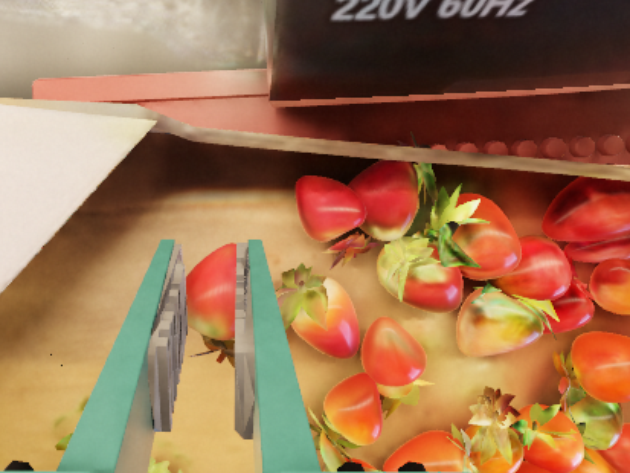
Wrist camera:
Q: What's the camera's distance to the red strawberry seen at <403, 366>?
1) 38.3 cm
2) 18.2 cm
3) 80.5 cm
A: 2) 18.2 cm
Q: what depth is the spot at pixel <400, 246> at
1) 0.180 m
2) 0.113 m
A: 1) 0.180 m
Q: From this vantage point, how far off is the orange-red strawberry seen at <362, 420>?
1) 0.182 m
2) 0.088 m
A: 1) 0.182 m
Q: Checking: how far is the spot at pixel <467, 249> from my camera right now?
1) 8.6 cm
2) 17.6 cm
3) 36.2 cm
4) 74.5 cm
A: 2) 17.6 cm
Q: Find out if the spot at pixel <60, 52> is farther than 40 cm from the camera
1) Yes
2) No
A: 2) No
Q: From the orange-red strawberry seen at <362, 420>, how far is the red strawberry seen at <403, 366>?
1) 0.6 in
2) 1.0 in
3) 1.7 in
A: 2) 1.0 in
